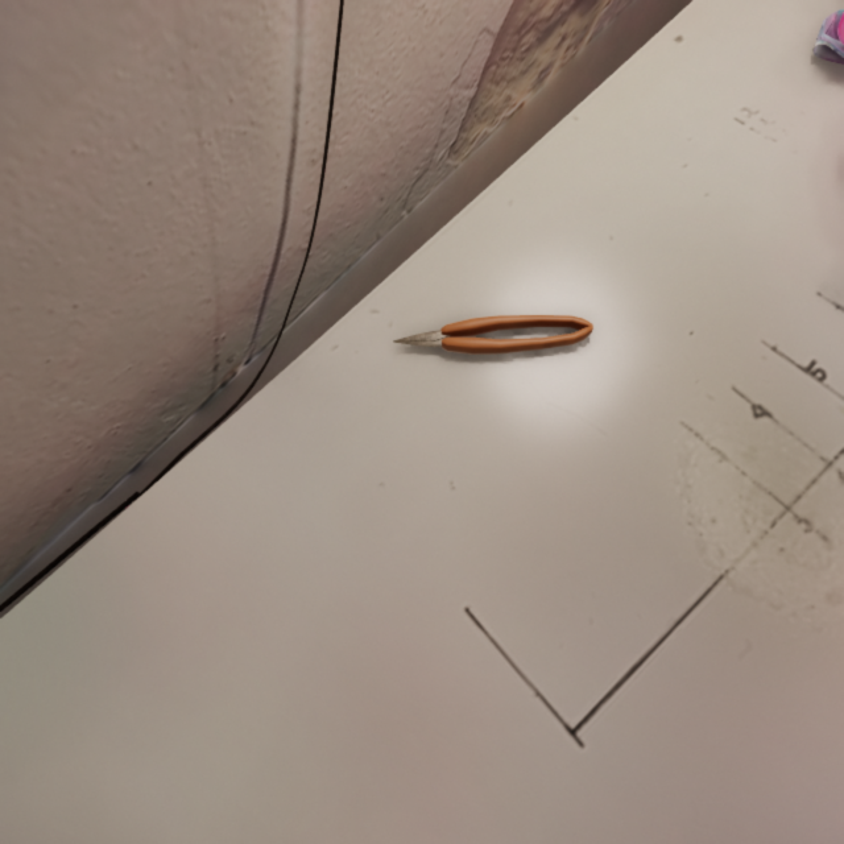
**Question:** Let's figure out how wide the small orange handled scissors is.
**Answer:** Somewhere near 0.8 inches.

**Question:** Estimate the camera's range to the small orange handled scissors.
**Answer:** Depth: 10.3 inches.

